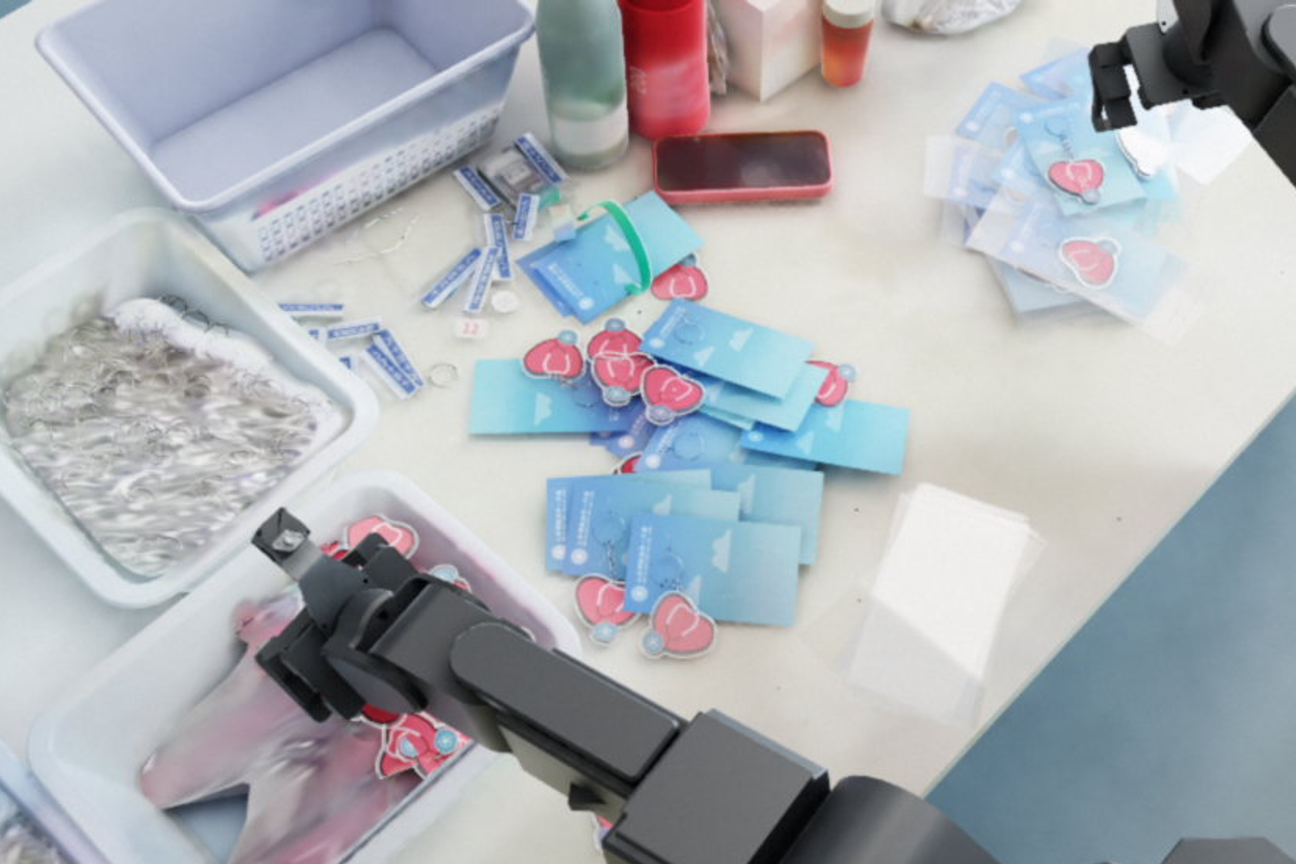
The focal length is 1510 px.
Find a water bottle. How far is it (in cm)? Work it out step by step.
Location: (600, 109)
Edges: (542, 85), (624, 79)
Apparent size = sqrt((624 - 542)^2 + (85 - 79)^2) = 82 px
True size: about 7.4 cm
Distance = focal length * true size / apparent size = 1510 * 7.4 / 82 = 136.3 cm
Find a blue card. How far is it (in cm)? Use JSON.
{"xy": [797, 497], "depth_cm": 120.4}
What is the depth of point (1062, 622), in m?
1.167
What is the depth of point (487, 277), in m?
1.335
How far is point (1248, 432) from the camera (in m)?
1.261
